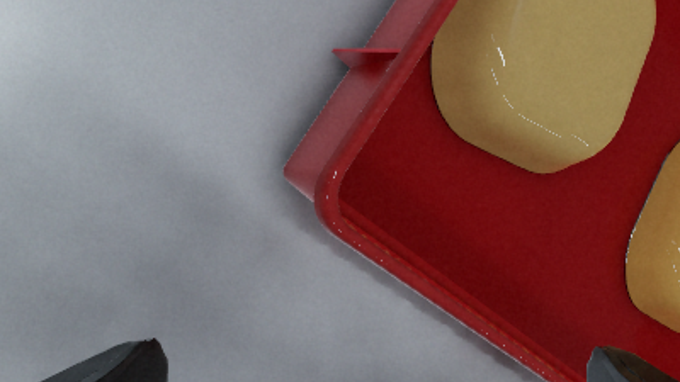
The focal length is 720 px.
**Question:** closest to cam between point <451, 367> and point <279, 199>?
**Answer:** point <279, 199>

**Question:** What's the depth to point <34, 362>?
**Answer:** ~30.8cm

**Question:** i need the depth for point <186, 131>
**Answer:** ~31.9cm

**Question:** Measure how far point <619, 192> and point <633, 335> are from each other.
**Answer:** ~11.2cm

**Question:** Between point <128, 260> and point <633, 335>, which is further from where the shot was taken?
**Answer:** point <633, 335>

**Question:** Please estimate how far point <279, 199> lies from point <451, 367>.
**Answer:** ~15.8cm

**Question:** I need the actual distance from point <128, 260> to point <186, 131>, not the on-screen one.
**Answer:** ~6.1cm

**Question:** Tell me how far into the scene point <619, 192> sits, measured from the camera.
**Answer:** ~46.1cm

